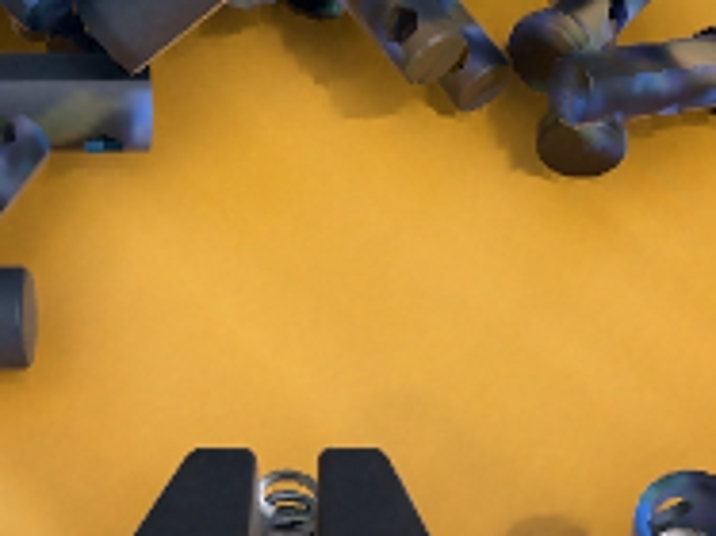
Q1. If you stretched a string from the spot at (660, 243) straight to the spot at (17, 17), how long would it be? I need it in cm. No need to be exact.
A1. 6 cm.

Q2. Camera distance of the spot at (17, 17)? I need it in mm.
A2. 187 mm.

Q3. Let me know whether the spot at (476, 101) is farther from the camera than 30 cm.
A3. No.

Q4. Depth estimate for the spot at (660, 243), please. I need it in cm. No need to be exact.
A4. 19 cm.

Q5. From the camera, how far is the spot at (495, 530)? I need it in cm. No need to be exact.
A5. 17 cm.

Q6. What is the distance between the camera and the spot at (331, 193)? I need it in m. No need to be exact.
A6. 0.19 m.

